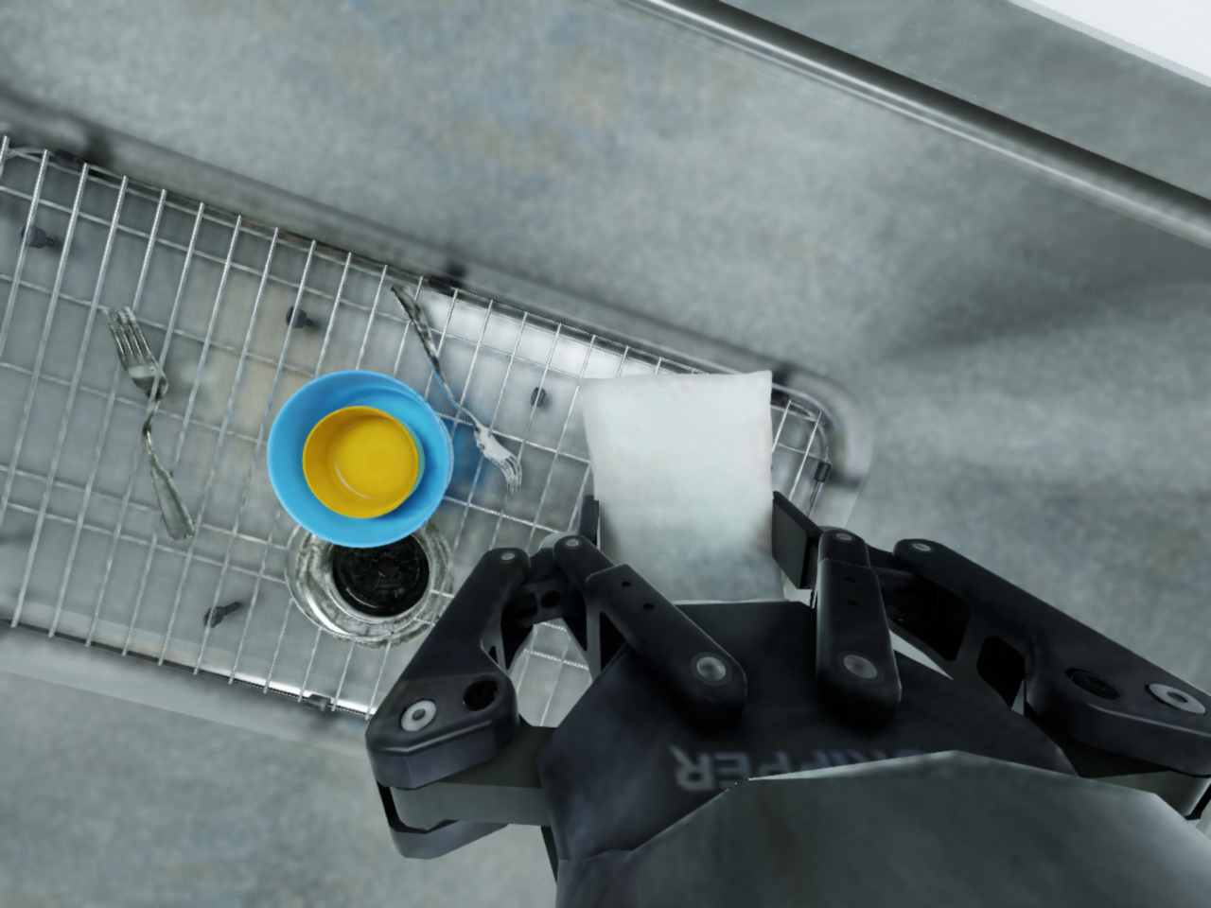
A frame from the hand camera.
Could a parallel gripper set to 3.2 cm close around the yellow bowl seen at (373, 471)? Write 1 for yes and 0 for no.

0

depth of the sink grid rack seen at (216, 615)
Answer in a sentence.

Along the camera's viewing axis, the sink grid rack seen at (216, 615) is 29.3 cm out.

Report the depth value at the utensil seen at (482, 440). Answer in a sentence.

From the viewpoint of this photo, the utensil seen at (482, 440) is 28.5 cm away.

